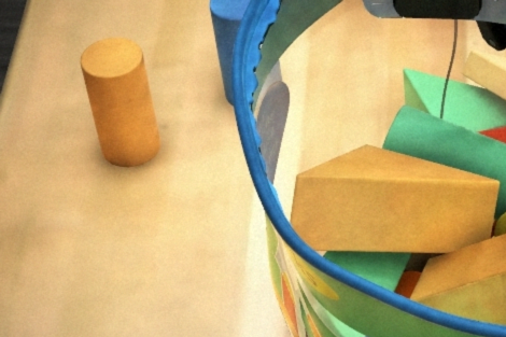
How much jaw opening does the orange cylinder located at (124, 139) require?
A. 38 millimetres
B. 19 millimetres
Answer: A
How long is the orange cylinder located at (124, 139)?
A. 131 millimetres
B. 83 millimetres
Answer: B
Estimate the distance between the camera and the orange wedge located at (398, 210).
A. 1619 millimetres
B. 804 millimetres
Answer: B
